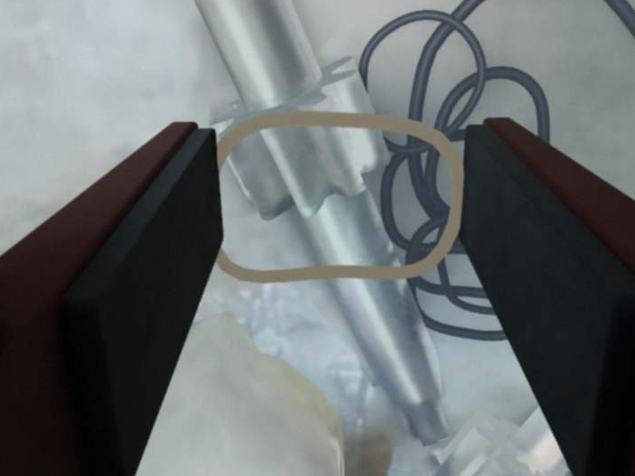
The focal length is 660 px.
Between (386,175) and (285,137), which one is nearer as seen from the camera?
(285,137)

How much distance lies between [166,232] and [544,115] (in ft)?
0.42

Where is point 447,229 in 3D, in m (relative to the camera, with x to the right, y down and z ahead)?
(0.022, -0.001, 0.111)

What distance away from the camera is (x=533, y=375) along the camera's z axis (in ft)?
0.23

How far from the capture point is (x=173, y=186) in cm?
7.8

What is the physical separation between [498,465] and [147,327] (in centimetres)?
15.2

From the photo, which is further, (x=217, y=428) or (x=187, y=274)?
(x=217, y=428)

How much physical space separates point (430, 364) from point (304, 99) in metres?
0.10

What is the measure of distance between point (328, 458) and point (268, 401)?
0.95 inches

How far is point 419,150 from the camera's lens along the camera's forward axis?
16.9 cm

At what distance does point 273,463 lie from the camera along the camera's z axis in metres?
0.17

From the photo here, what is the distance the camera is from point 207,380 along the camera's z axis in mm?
169

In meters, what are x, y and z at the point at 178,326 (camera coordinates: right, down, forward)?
(-0.016, 0.010, 0.078)

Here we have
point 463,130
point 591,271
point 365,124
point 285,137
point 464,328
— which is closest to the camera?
point 591,271

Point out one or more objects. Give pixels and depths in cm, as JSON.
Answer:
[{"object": "tan ring", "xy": [349, 119], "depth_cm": 10.4}]

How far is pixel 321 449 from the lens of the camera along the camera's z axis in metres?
0.19

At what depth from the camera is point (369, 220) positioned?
178 mm

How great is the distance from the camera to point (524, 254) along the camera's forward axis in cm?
7.4
